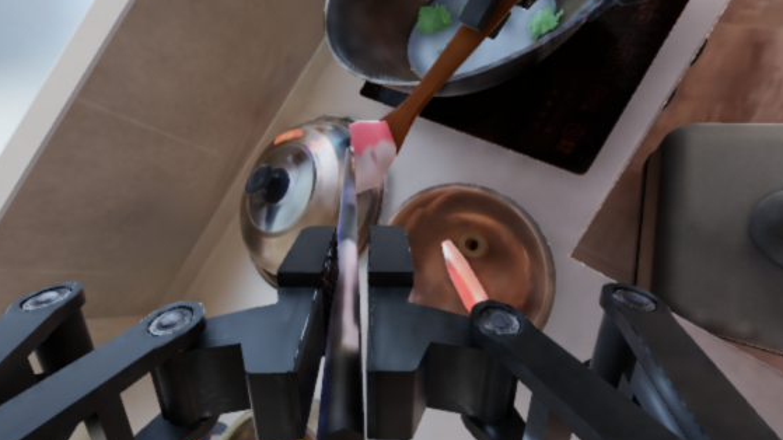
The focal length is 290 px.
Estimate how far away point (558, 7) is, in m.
0.354
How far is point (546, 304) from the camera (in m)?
0.274
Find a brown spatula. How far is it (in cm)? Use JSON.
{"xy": [455, 55], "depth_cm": 19.9}
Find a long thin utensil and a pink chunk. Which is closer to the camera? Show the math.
Long thin utensil: pixel (343, 348), depth ≈ 4.6 cm
Pink chunk: pixel (380, 145), depth ≈ 24.0 cm
Comparison: 4.6 < 24.0
Answer: long thin utensil
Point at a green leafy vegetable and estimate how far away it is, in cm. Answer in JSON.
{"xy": [434, 20], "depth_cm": 45.6}
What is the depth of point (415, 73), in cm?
43.0
